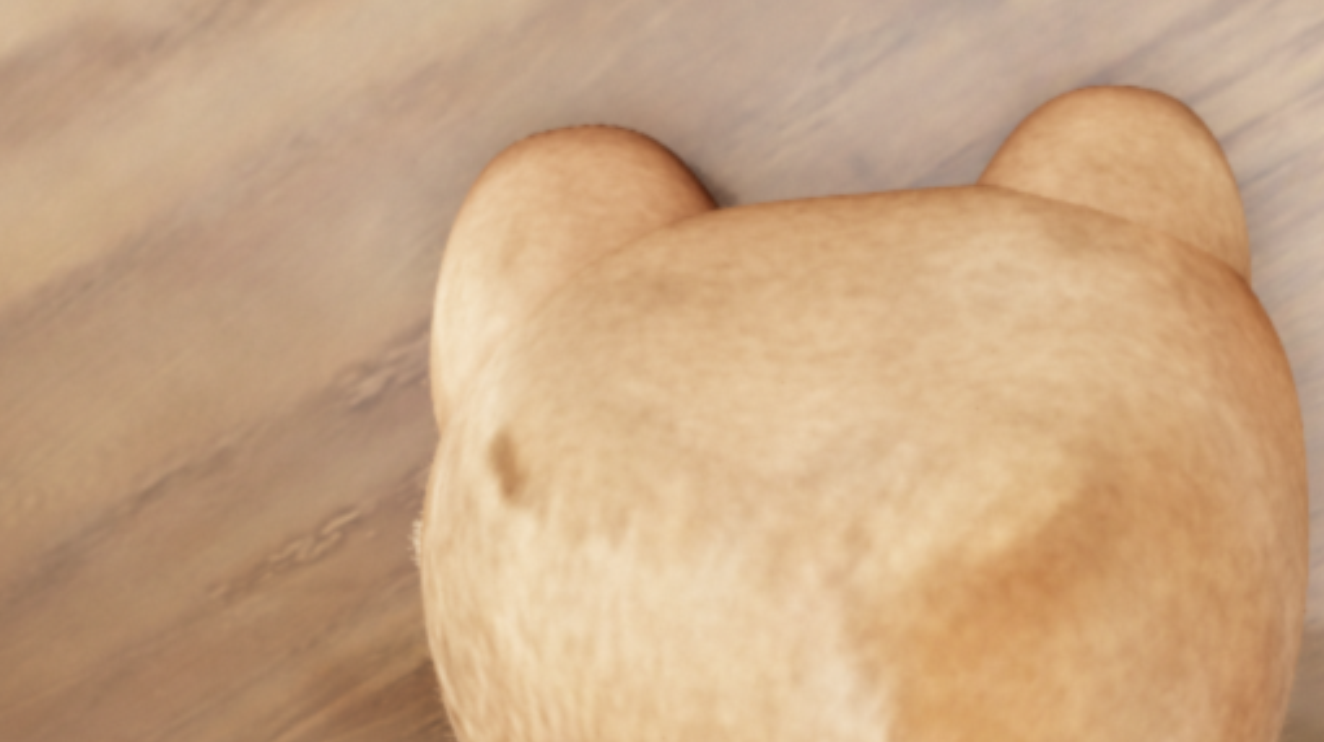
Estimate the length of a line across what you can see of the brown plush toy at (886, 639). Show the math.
Actual size ≈ 7.3 cm
Edges: (432, 669), (1313, 611)
Size in pixels = √((1313 − 432)² + (669 − 611)²) = 883 px
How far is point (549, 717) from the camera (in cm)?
11.9
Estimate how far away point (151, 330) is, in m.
0.167
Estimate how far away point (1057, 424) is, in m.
0.119
